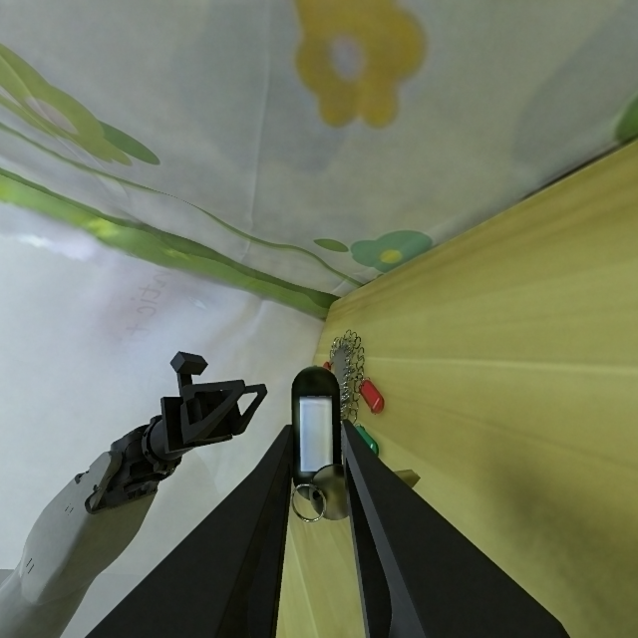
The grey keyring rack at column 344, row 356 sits 41.6 cm from the camera.
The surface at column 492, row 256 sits 20.6 cm from the camera.
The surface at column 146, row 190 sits 37.4 cm from the camera.
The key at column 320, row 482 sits 10.2 cm from the camera.
